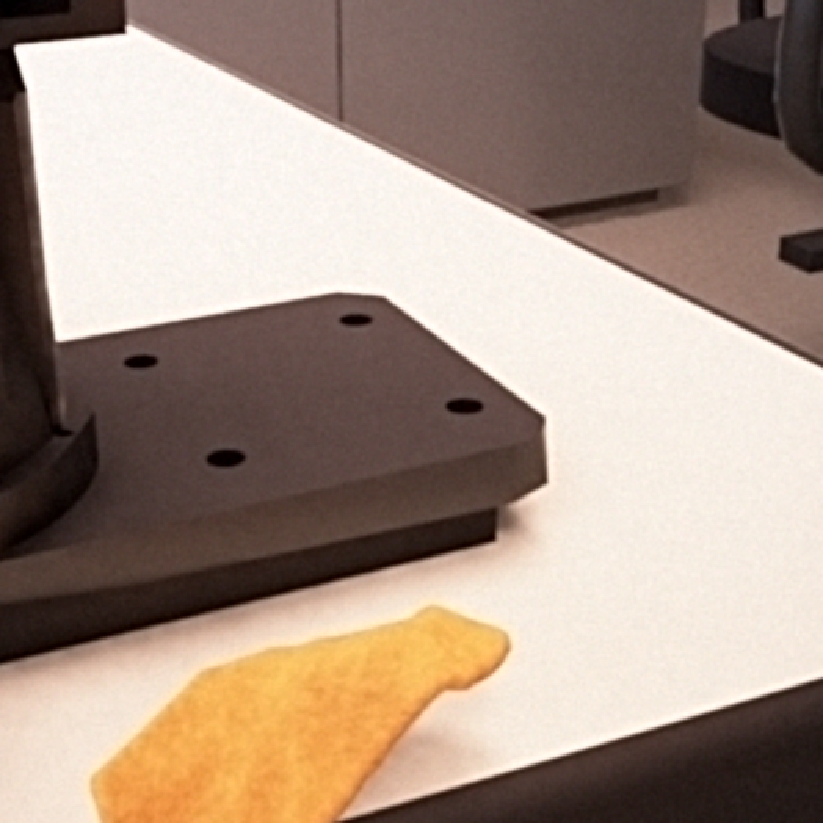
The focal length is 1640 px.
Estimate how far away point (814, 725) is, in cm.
21.3
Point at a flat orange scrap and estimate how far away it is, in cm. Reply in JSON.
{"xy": [179, 812], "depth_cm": 18.6}
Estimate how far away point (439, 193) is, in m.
0.407
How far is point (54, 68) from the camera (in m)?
0.540
